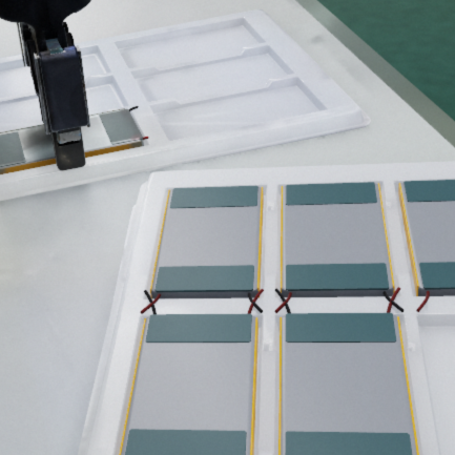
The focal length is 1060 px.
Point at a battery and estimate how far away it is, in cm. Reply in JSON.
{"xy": [358, 447], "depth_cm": 49.3}
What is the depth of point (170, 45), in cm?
100.8
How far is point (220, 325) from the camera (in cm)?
58.5
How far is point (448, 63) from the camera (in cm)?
90.7
